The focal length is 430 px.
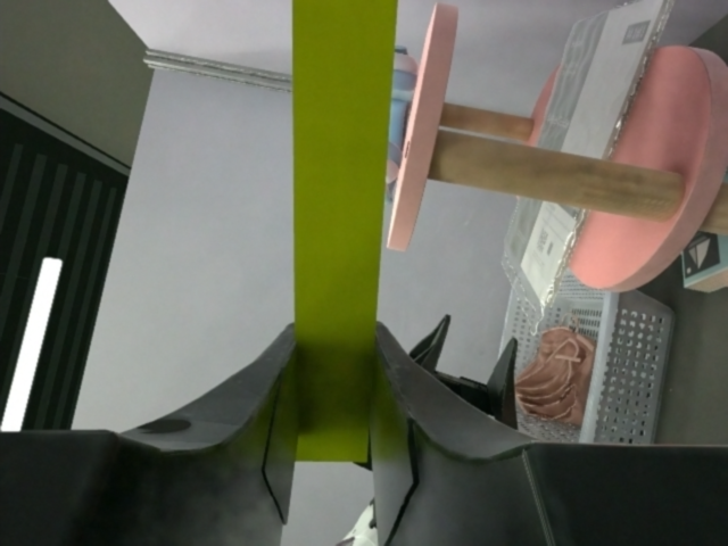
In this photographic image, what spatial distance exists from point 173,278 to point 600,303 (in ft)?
2.668

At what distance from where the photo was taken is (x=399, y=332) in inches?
35.71

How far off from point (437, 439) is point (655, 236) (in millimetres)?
284

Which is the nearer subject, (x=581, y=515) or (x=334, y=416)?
(x=581, y=515)

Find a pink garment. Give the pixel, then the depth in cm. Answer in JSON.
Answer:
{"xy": [560, 362], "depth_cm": 73.7}

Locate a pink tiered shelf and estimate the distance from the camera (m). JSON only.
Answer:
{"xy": [655, 167], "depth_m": 0.293}

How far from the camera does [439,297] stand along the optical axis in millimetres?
910

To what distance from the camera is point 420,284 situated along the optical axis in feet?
2.993

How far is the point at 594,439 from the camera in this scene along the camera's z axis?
0.492 meters

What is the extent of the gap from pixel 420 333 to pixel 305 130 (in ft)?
2.733

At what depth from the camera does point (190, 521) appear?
0.046 m

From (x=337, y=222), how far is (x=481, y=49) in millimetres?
721

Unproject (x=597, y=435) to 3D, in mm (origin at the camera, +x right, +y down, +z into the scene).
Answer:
(266, 184, 493)

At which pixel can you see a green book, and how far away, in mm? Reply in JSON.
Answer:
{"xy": [338, 361], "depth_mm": 122}

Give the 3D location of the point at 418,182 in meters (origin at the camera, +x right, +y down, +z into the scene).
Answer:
(0.034, -0.056, 0.270)

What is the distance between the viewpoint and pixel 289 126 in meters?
0.937

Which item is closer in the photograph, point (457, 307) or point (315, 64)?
point (315, 64)

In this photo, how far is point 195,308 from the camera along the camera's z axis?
0.916 meters

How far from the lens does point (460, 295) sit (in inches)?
35.83
